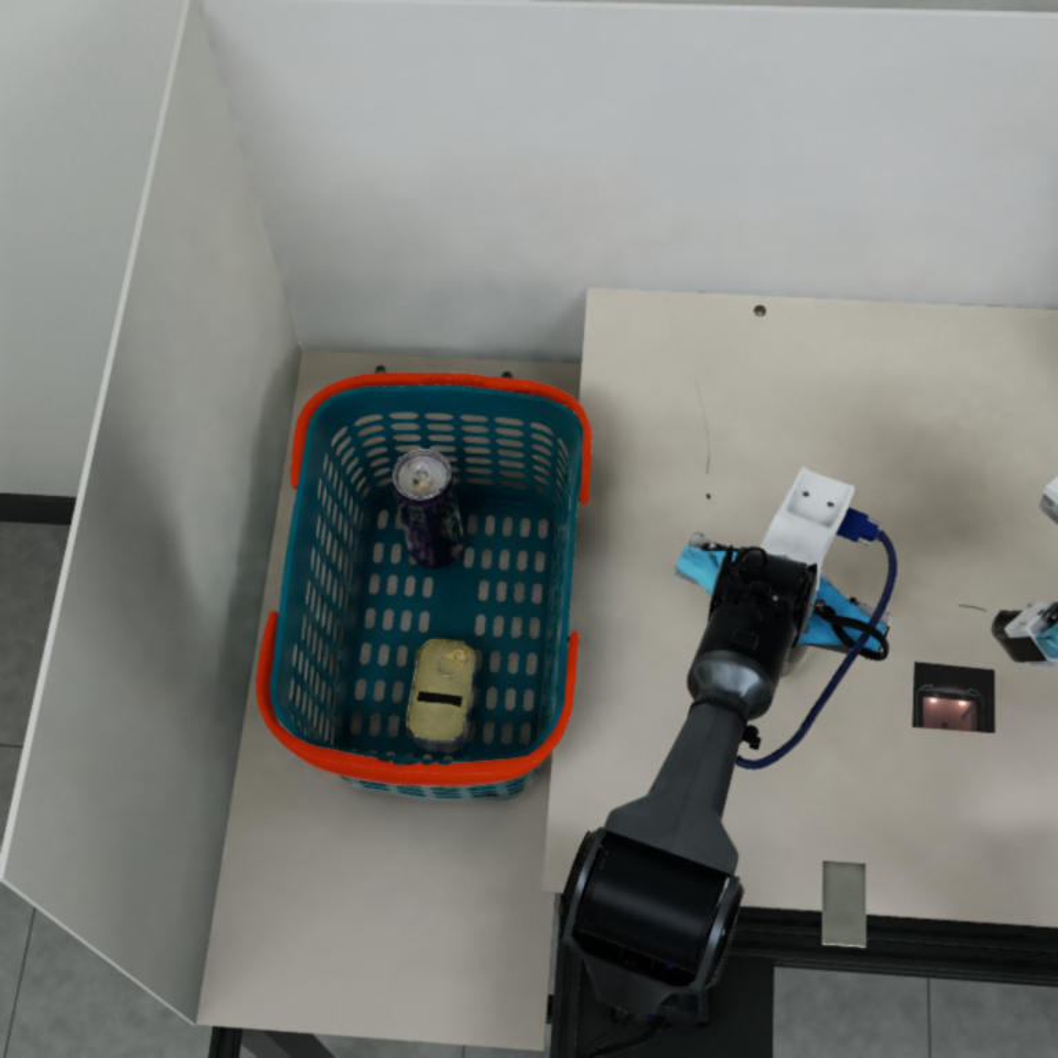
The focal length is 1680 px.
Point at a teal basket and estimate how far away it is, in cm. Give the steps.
Pixel: (442, 394)
Endpoints: (283, 568), (570, 599)
Size in pixels = √((570 − 283)² + (599 − 568)²) = 289 px
Actual size ≈ 25.5 cm
Depth = focal length × actual size / size in pixels = 1680 × 25.5 / 289 = 148.2 cm
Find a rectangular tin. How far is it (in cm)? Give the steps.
Pixel: (434, 714)
Endpoints: (432, 750), (451, 640)
Size in pixels = √((451 − 432)² + (750 − 640)²) = 112 px
Actual size ≈ 10.6 cm
Depth = focal length × actual size / size in pixels = 1680 × 10.6 / 112 = 159.0 cm
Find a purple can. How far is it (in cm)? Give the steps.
Pixel: (437, 496)
Endpoints: (399, 514), (457, 503)
Size in pixels = √((457 − 399)² + (514 − 503)²) = 59 px
Actual size ≈ 5.6 cm
Depth = focal length × actual size / size in pixels = 1680 × 5.6 / 59 = 159.5 cm
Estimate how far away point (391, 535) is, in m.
1.712
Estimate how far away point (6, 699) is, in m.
2.420
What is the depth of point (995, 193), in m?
1.480
